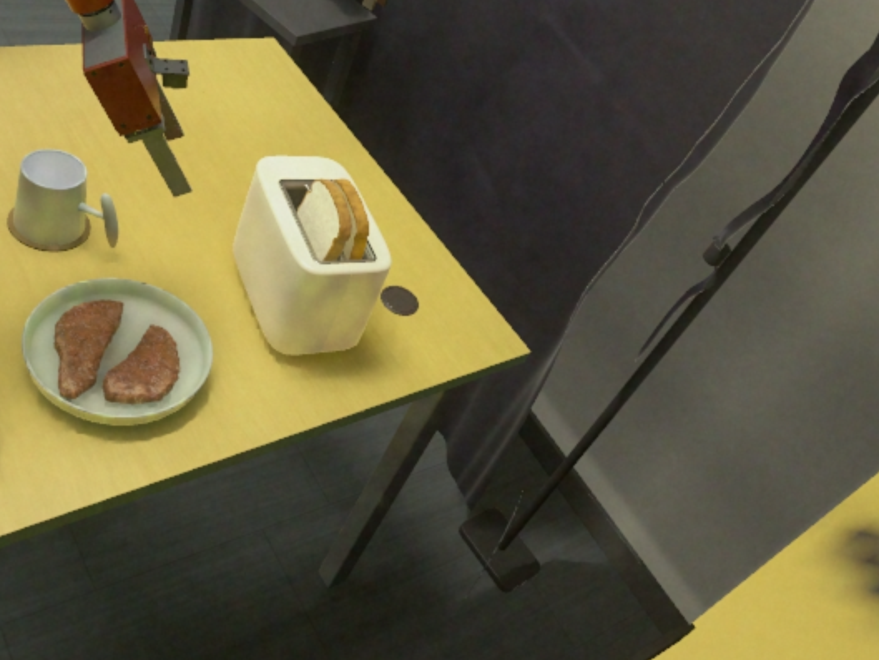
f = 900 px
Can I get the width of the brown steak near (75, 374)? 6.0 centimetres
